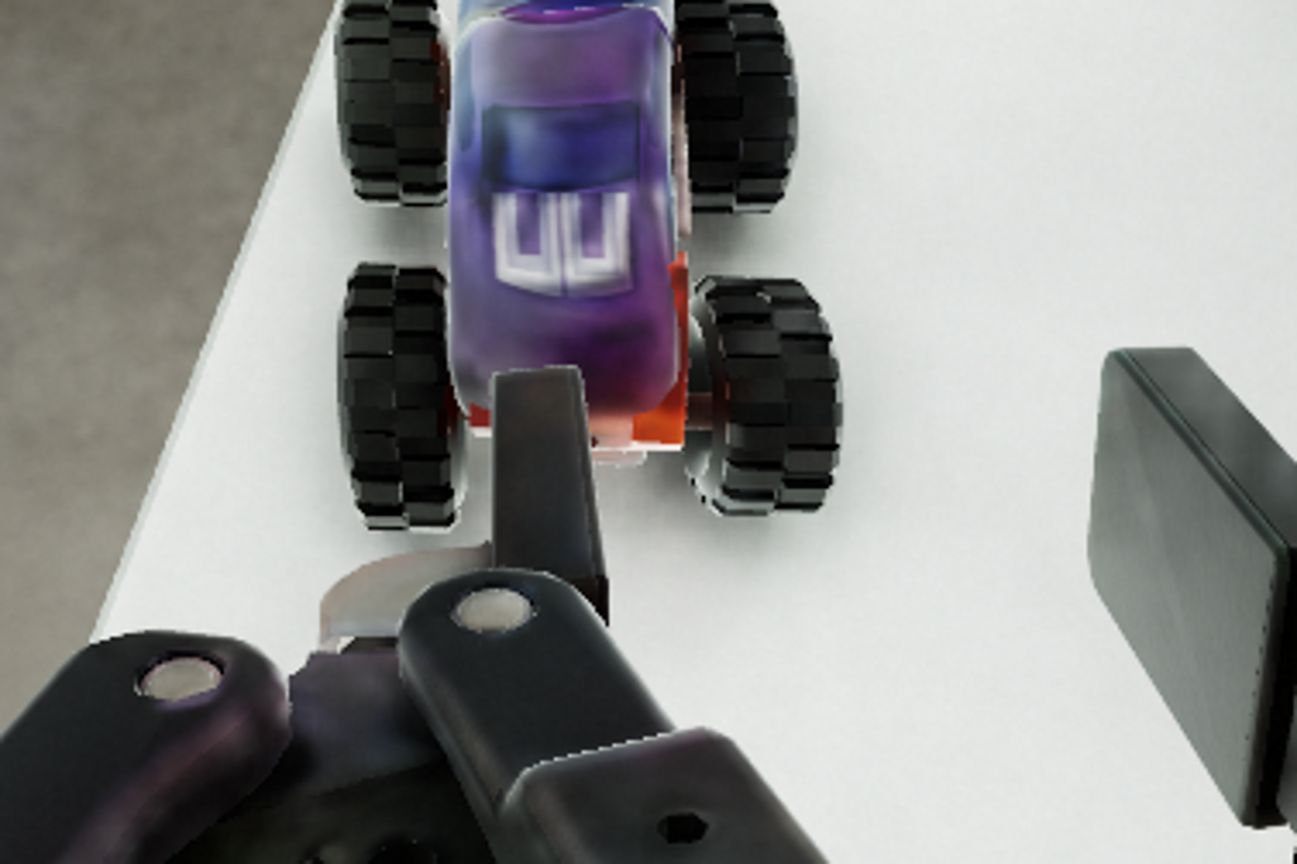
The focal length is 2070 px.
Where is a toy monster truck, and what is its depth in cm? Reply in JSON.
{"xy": [552, 180], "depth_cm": 21.7}
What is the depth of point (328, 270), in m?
0.264
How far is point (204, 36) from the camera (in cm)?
116.6
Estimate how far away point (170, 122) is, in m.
1.143
